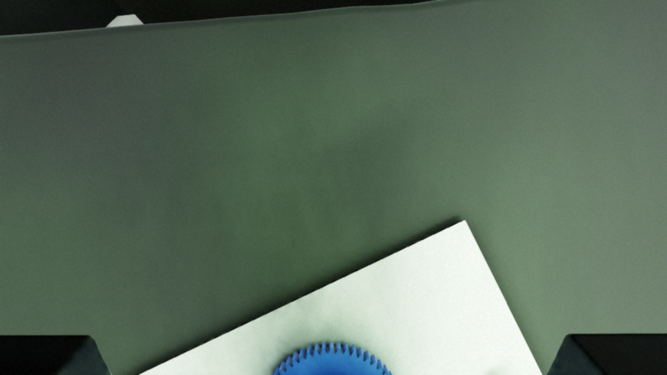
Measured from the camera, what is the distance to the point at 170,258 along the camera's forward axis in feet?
0.574

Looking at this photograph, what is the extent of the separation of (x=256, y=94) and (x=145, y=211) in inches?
2.95

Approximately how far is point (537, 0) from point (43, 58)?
23.9cm

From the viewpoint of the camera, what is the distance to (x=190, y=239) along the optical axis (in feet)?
0.578

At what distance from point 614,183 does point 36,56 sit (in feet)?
0.918

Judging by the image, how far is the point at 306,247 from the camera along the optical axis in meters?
0.177

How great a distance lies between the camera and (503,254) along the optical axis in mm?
178

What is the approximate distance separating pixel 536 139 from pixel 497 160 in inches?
0.85

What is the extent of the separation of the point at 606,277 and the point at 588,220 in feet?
0.089

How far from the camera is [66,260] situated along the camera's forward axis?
0.174 metres

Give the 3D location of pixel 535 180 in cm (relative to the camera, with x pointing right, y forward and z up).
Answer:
(9.6, 18.2, 0.3)

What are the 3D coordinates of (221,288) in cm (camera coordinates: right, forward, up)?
(-5.1, 17.4, -4.6)

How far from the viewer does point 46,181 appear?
17.7 centimetres

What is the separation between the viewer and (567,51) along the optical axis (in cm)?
18.3

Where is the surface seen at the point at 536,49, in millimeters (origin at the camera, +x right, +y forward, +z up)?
(97, 183, 66)

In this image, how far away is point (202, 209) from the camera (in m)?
0.178

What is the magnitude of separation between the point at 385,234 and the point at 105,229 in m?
0.129

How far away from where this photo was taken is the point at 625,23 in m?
0.185
